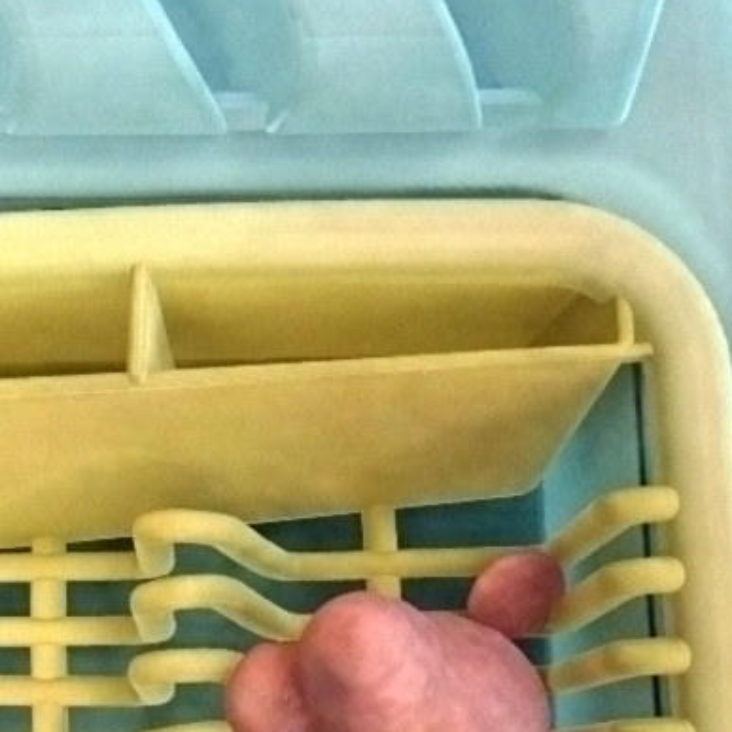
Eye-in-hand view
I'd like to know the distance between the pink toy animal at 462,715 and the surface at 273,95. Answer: 0.076 m
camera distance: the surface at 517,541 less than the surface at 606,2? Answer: No
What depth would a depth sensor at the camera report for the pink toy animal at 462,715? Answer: 0.143 m
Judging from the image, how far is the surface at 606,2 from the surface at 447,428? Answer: 0.054 m
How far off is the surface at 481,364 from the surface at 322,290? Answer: 0.023 m
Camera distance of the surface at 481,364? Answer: 0.145 m
